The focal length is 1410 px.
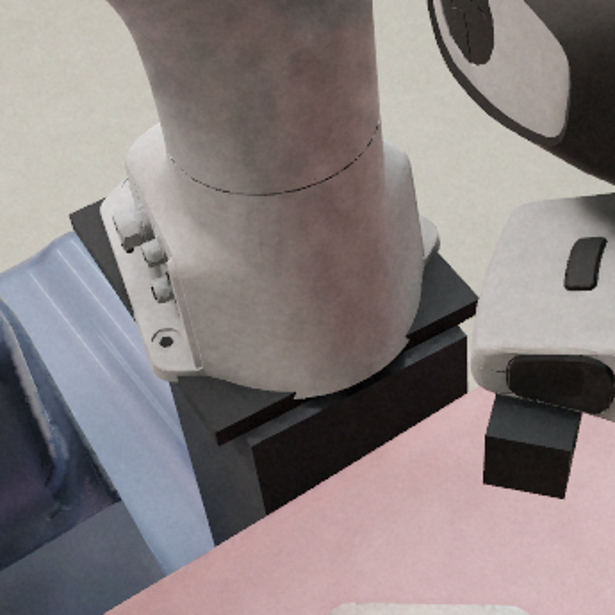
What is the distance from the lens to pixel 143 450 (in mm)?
1214

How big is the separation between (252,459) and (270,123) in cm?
21.3

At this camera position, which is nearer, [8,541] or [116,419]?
[8,541]

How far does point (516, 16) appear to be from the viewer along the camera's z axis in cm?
36.7

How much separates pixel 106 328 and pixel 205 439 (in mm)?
422

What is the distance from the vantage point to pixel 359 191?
710mm

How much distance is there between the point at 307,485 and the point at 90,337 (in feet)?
1.71

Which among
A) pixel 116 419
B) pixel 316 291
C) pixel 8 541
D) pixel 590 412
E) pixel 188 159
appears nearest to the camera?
pixel 590 412

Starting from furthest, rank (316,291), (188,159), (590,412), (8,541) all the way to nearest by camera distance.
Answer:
(8,541), (316,291), (188,159), (590,412)

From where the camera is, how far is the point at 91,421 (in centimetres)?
124.0

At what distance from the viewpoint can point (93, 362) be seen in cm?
128.3

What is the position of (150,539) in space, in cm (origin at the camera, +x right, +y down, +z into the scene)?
(-12.9, 19.0, 115.0)

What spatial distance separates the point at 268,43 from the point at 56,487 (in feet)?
1.33

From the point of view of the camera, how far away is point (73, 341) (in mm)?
1303

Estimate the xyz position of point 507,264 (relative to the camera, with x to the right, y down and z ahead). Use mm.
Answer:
(60, -13, 430)

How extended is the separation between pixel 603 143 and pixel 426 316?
1.433 feet

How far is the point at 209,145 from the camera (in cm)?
66.8

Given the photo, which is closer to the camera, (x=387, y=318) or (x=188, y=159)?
(x=188, y=159)

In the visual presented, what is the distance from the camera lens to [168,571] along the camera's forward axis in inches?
44.35

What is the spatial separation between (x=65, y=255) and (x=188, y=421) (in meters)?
0.47

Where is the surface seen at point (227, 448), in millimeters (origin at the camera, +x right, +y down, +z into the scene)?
(-48, 84, 837)

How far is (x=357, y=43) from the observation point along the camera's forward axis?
25.64 inches

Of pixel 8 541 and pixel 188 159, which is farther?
pixel 8 541
